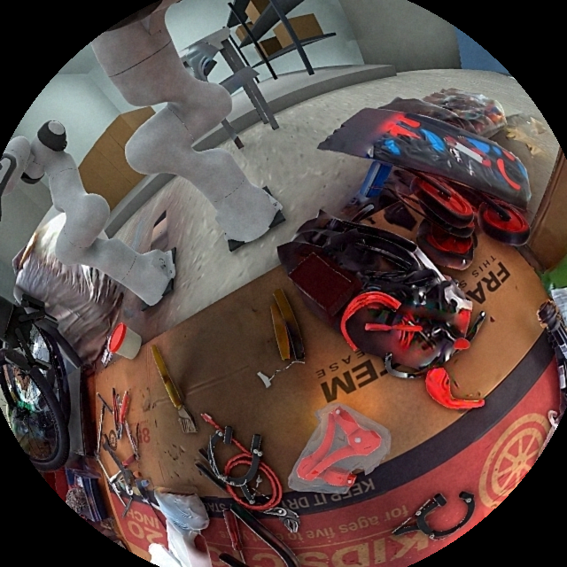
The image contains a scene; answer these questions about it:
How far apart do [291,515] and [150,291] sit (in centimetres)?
67.4

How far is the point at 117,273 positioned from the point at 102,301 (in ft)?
1.108

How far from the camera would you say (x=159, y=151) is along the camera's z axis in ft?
0.962

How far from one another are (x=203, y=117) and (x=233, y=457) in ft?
2.082

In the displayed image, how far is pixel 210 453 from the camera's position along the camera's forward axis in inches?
11.64

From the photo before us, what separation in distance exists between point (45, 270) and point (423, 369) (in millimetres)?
1121

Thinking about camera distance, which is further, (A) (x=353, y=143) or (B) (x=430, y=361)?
(A) (x=353, y=143)

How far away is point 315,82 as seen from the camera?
1.072m

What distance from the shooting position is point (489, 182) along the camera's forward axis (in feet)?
0.835

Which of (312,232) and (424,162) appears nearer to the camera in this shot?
(424,162)

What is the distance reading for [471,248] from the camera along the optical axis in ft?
0.919

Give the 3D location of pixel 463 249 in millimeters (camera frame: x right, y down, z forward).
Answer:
(328, -62, 287)

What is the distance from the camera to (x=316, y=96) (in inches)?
45.21

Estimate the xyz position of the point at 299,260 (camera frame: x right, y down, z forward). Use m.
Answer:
(0.030, -0.045, 0.404)

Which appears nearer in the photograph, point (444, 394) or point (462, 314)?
point (444, 394)

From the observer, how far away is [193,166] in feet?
1.162

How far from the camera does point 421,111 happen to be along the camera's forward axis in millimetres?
359
